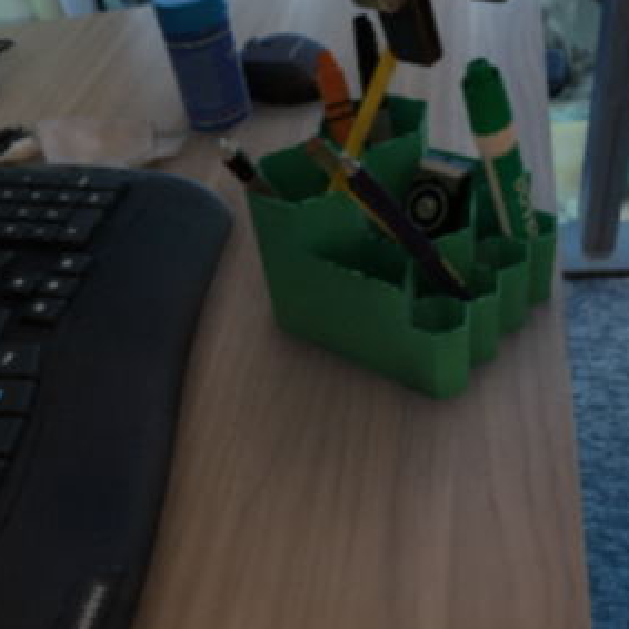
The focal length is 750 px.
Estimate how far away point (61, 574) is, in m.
0.30
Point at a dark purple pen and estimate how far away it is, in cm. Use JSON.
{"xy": [401, 223], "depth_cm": 30.3}
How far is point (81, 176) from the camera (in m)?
0.49
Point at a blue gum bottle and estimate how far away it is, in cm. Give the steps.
Position in the image: (210, 85)
Edge pixels: (171, 63), (237, 47)
Apparent size = sqrt((237 - 171)^2 + (63 - 47)^2) = 68 px
Actual size: about 5.1 cm
Depth = focal length * actual size / apparent size = 750 * 5.1 / 68 = 56.2 cm
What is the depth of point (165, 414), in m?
0.36
